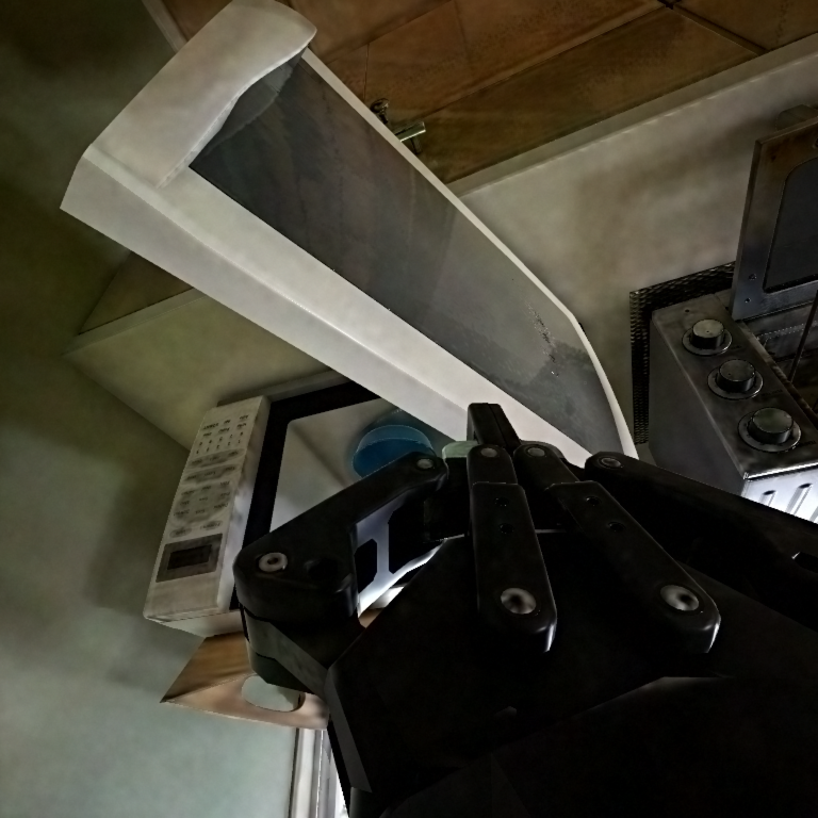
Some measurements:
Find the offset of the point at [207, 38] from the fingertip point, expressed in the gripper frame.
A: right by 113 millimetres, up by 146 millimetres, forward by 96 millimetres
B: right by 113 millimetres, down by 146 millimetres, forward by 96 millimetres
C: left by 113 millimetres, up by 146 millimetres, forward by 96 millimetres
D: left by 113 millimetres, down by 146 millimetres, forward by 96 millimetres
C
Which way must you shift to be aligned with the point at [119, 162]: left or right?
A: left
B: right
A
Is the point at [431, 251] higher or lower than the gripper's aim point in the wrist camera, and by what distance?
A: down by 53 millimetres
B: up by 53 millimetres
B
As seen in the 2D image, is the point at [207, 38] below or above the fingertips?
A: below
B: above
B
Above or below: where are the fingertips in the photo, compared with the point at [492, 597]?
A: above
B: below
A
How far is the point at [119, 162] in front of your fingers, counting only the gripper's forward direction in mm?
11 millimetres
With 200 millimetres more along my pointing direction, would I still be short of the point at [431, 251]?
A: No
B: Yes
A
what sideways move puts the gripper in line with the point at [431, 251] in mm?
left by 8 millimetres
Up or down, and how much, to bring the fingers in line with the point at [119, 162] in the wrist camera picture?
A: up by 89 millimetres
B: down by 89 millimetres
A
